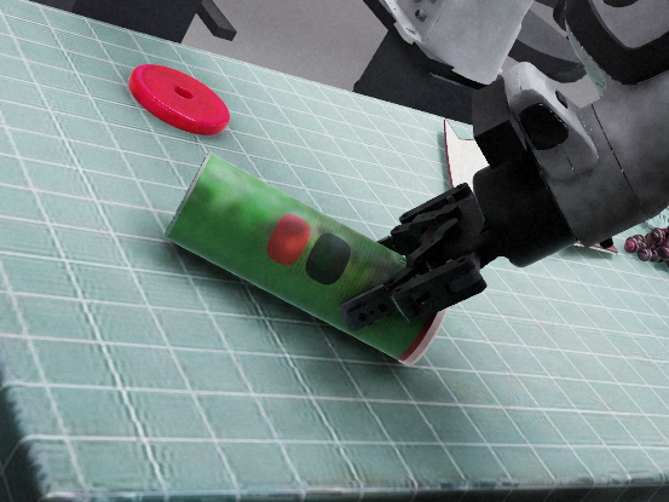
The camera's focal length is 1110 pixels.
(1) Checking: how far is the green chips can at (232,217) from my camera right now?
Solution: 76.2 cm
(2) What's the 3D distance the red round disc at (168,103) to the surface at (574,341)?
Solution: 42.7 cm
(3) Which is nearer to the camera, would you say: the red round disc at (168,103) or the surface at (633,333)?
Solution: the red round disc at (168,103)
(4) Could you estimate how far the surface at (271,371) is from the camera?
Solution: 73.6 cm
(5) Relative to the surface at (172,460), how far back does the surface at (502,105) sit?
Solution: 11.1 cm
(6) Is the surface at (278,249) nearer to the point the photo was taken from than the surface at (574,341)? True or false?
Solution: true
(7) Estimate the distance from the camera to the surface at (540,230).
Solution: 73.8 cm
